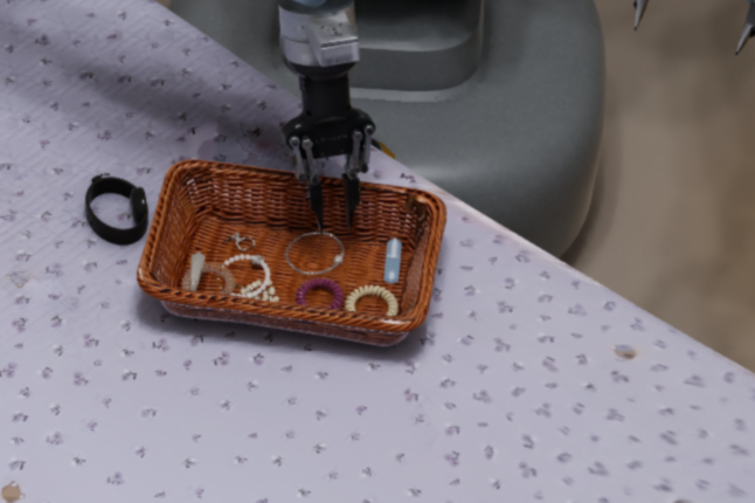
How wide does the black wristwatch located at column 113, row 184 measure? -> 7 cm
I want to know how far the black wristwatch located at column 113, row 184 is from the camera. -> 302 cm
